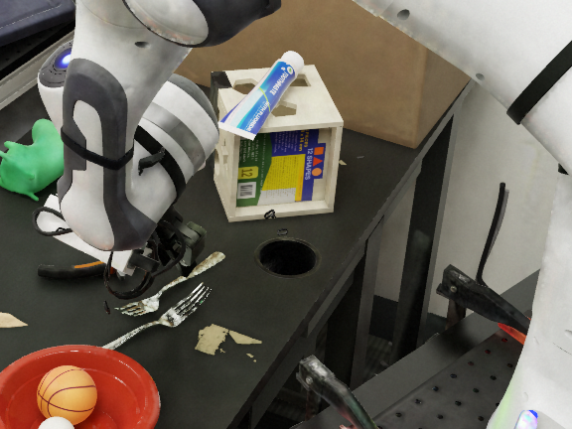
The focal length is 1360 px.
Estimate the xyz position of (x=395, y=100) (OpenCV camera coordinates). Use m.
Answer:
(0.150, -0.156, 1.871)

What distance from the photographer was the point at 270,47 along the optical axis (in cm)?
191.5

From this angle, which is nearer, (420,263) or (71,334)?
(71,334)

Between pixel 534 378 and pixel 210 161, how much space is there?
851mm

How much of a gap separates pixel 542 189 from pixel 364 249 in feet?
2.333

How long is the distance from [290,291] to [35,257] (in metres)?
0.313

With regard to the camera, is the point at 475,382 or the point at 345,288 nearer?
the point at 475,382

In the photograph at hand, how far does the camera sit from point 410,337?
2293 millimetres

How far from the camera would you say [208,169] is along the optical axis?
5.998 ft

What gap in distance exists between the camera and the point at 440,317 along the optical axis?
2626 mm

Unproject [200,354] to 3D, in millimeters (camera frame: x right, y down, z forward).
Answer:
(-96, 157, 1527)

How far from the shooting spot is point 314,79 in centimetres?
176.1

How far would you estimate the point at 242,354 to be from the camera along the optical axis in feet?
5.024

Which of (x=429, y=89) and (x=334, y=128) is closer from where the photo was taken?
(x=334, y=128)

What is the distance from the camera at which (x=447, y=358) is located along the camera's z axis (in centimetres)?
127.0

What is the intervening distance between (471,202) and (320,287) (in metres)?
0.882

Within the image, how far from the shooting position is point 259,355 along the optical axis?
1532 mm

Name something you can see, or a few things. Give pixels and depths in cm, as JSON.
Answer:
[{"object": "green toy", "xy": [15, 175], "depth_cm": 172.7}, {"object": "silver fork", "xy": [176, 319], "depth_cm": 156.7}, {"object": "pliers", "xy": [92, 268], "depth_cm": 161.6}, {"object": "toothpaste tube", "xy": [254, 110], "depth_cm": 165.5}, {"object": "orange ball", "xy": [78, 392], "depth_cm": 138.5}]
